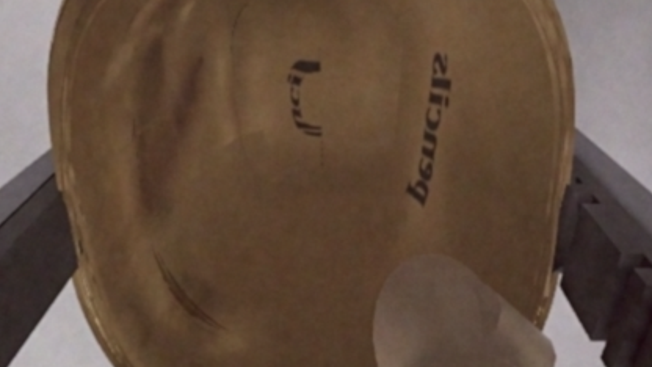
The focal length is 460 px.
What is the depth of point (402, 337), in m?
0.057
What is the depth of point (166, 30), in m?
0.080
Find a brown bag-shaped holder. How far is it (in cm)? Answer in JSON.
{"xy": [376, 41], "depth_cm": 11.8}
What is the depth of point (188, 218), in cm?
9.7
